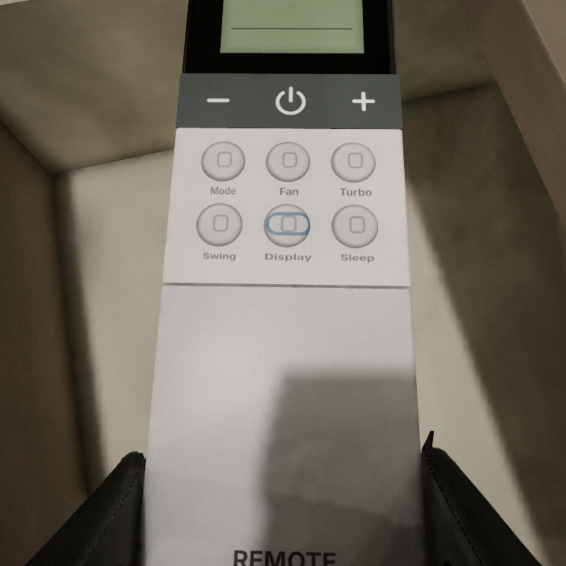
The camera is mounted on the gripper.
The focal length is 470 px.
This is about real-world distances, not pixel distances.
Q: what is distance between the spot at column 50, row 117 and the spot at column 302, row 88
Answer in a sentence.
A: The spot at column 50, row 117 and the spot at column 302, row 88 are 15.8cm apart.
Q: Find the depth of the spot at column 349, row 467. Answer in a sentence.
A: Along the camera's viewing axis, the spot at column 349, row 467 is 9.1cm out.
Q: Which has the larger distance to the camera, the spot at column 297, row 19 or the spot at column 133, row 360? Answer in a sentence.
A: Comparing the spot at column 133, row 360 and the spot at column 297, row 19, the more distant object is the spot at column 133, row 360.
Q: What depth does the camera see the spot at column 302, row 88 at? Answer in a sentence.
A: By my estimate, the spot at column 302, row 88 is 11.4cm from the camera.
